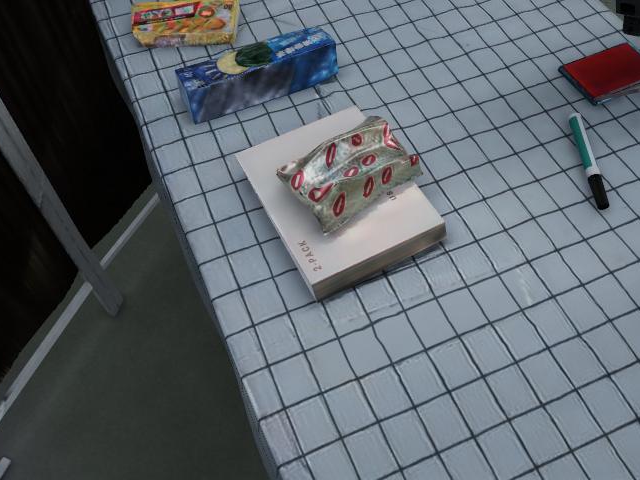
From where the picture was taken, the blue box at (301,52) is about 787 mm away.
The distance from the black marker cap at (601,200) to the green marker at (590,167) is 49 mm.
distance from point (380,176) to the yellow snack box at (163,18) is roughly 460 mm
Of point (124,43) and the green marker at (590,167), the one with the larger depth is point (124,43).
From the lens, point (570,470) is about 544 mm away.
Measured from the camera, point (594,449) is 554 mm away.
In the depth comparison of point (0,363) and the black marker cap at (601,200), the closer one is the black marker cap at (601,200).
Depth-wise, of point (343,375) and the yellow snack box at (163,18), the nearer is point (343,375).
